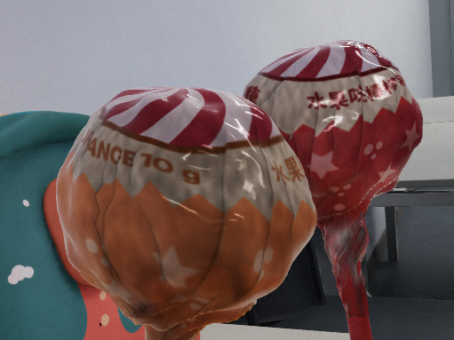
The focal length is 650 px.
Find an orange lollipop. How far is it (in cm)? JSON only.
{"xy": [181, 174], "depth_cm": 6.2}
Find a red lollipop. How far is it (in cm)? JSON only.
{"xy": [355, 162], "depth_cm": 9.8}
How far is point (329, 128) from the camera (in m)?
0.095
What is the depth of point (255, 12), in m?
1.644
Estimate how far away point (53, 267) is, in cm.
41.6
